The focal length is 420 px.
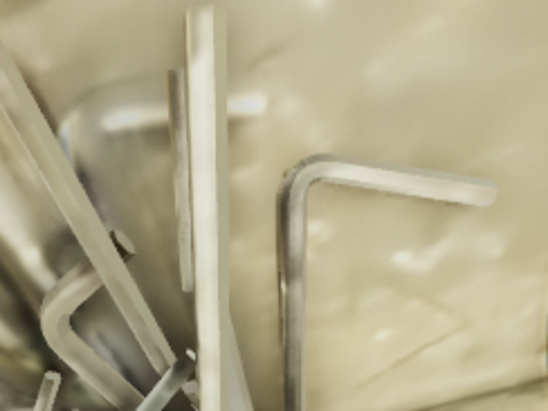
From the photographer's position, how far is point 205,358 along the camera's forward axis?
104 mm

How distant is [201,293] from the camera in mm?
102

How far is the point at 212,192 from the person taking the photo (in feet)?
0.329

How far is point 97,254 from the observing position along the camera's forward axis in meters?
0.102

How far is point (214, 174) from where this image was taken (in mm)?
100

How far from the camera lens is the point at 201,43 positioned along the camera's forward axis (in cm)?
9.8
